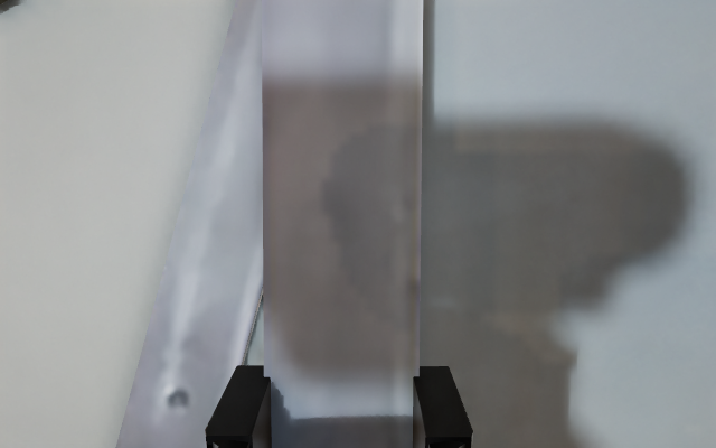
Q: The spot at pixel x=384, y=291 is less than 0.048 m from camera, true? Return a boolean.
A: false
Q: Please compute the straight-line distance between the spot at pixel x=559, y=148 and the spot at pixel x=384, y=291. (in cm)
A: 8.7
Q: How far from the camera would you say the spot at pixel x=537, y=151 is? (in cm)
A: 15.2
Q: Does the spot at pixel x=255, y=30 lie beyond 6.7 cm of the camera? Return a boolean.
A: true
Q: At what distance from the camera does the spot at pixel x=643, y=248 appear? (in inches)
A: 6.1
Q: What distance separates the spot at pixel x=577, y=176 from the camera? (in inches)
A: 6.0
